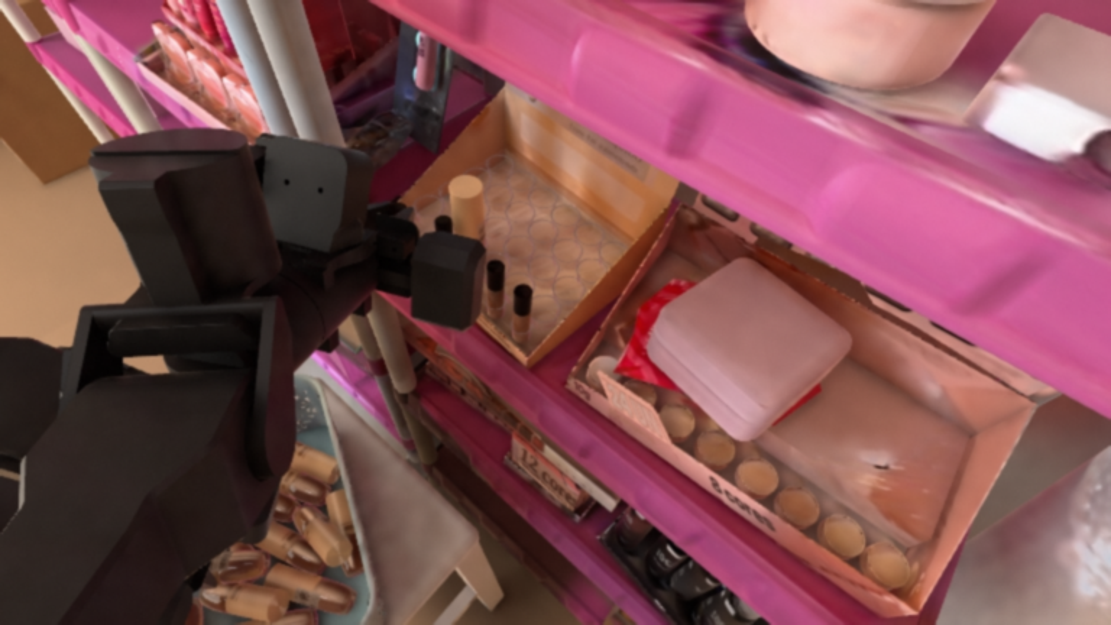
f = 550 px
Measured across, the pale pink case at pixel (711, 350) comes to 10.2 cm.
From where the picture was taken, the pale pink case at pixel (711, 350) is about 35.8 cm away.
